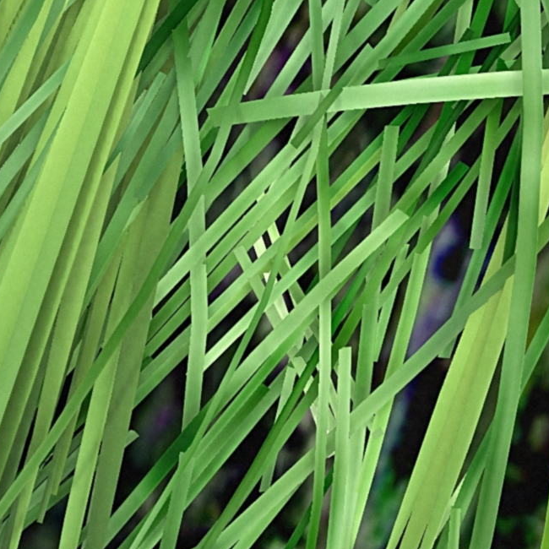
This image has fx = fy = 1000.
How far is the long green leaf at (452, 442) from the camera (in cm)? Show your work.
Real size ≈ 1.1 cm
Edge pixels: (425, 433), (468, 448)
Size in pixels = √((468 − 425)² + (448 − 433)²) = 46 px
Depth = focal length × real size ÷ size in pixels = 1000 × 1.1 ÷ 46 = 23.9 cm
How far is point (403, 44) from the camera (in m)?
0.24
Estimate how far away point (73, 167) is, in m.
0.22
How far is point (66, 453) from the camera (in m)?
0.23
